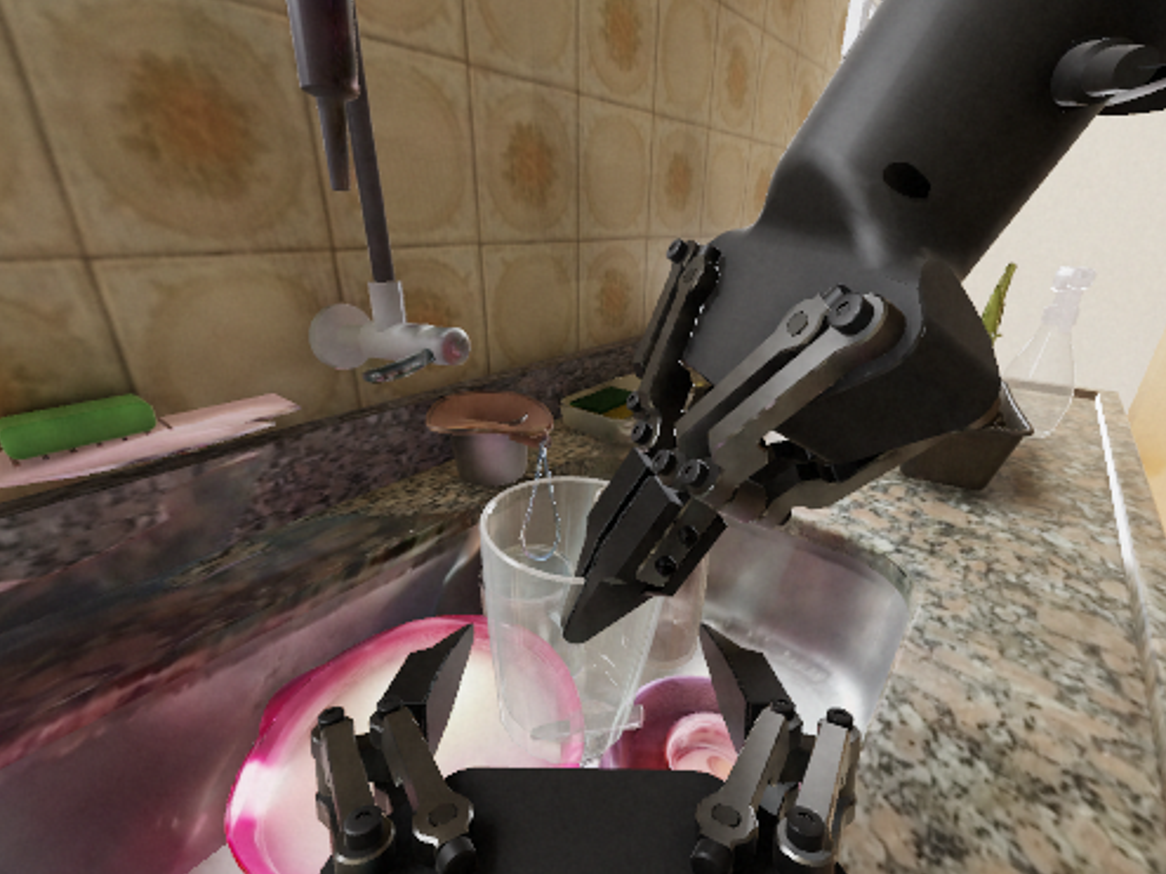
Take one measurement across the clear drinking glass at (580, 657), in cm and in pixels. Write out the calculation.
Actual span ~ 10.4 cm
Opposite edges: (562, 476), (590, 758)
Apparent span = sqrt((590 - 562)**2 + (758 - 476)**2) = 283 px
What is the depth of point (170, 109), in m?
0.328
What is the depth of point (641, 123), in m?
0.670
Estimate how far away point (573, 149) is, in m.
0.592
